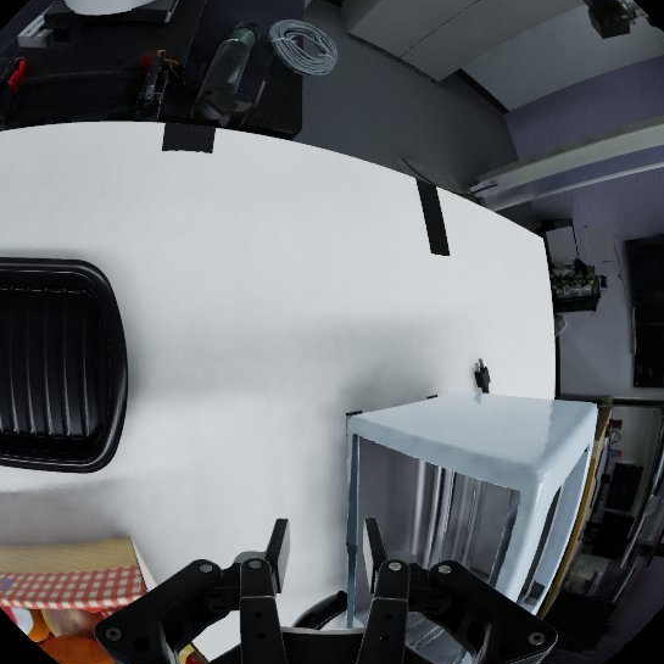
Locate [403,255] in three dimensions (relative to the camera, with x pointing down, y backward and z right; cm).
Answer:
(-9.3, -35.2, 8.7)

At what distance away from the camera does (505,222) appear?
0.52 m

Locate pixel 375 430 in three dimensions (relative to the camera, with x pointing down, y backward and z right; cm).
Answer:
(7.9, -23.3, 3.5)

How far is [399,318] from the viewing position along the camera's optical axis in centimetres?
34.3

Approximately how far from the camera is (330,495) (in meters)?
0.29

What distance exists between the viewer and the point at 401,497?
28.1 cm

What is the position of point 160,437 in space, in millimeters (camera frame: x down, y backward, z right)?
(87, -206, -138)

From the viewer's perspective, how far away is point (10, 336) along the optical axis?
0.450 feet

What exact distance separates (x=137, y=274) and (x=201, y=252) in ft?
0.19

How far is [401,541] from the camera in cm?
28.3

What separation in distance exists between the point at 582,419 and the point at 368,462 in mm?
192

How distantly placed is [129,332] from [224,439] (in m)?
0.12

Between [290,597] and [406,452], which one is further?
[290,597]

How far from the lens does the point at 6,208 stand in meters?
0.13

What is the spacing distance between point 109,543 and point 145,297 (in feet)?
0.70

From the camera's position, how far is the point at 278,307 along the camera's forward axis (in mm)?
265

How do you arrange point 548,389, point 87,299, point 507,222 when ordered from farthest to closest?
point 548,389
point 507,222
point 87,299

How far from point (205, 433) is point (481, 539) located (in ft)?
1.15

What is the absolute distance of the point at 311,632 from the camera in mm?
60

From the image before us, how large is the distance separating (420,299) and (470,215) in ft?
0.70

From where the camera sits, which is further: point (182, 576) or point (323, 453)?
point (323, 453)

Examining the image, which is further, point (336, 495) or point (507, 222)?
point (507, 222)

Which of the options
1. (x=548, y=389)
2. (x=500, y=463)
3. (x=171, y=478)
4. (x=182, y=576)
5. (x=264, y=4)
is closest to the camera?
(x=182, y=576)
